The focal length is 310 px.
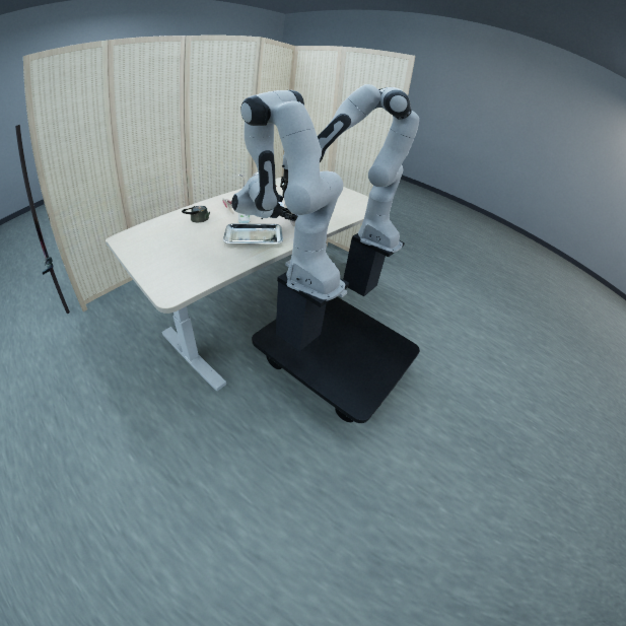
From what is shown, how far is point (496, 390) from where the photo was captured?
5.657ft

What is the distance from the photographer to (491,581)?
2.830ft

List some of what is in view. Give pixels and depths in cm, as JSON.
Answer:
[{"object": "silver metal tray", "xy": [241, 232], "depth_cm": 136.9}]

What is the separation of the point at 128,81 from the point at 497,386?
295.7 centimetres

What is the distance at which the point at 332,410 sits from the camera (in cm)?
154.1

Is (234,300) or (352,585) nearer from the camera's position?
(352,585)

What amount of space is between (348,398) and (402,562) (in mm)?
803

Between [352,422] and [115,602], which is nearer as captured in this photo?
[115,602]

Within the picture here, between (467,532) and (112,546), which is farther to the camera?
(467,532)

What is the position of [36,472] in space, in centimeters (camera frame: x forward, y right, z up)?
(96.0, -137.6, -80.0)

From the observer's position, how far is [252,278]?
2289 mm

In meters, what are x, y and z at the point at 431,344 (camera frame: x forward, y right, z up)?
(1.978, 0.797, -0.212)

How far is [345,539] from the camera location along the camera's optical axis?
105.5 centimetres

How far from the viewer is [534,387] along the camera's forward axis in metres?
1.759

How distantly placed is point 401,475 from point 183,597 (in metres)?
1.110

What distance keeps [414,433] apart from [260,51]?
254.0 centimetres

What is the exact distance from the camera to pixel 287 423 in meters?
1.457

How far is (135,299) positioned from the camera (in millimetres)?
1967
